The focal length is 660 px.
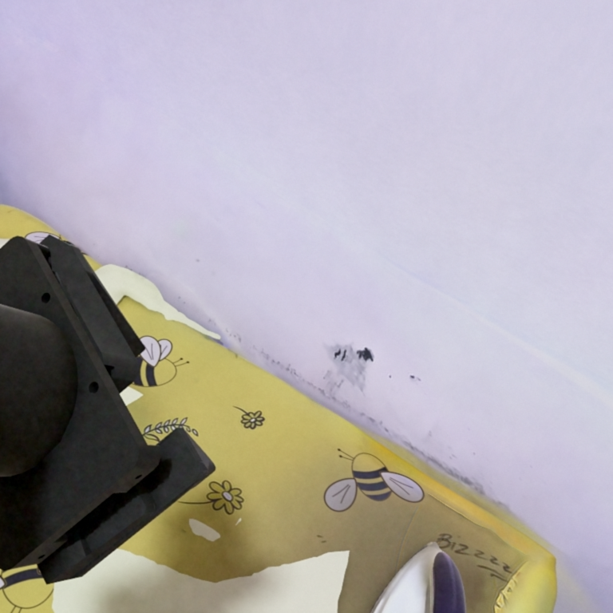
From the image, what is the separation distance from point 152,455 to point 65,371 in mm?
40

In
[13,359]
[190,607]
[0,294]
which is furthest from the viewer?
[190,607]

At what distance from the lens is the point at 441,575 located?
61.4 cm

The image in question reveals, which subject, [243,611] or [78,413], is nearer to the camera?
[78,413]

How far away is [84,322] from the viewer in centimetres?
23.3

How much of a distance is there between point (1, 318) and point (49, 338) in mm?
18

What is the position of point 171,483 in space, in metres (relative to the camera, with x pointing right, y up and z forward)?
(-0.048, -0.062, 0.233)

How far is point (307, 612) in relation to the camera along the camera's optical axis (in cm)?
66.8

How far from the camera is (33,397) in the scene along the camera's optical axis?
7.97 inches

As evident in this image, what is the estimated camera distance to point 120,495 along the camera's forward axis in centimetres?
23.2

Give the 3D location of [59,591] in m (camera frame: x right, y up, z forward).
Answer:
(-0.239, -0.276, 0.640)

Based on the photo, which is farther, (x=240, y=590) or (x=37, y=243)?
(x=240, y=590)

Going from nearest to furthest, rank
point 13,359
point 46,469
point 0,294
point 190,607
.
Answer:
point 13,359
point 46,469
point 0,294
point 190,607

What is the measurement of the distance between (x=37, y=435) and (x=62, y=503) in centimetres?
2.4

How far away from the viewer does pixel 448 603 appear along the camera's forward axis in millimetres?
574

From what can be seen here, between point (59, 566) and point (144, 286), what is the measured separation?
2.473ft

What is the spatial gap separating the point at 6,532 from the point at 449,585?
0.47 meters

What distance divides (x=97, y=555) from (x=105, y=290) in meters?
0.11

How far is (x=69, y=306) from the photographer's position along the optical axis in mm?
235

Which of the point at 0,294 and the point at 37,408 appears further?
the point at 0,294

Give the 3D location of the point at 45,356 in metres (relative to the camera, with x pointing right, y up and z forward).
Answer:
(-0.083, -0.016, 0.211)

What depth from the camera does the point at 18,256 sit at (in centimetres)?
24.3

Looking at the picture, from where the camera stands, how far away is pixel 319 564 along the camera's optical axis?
0.71m
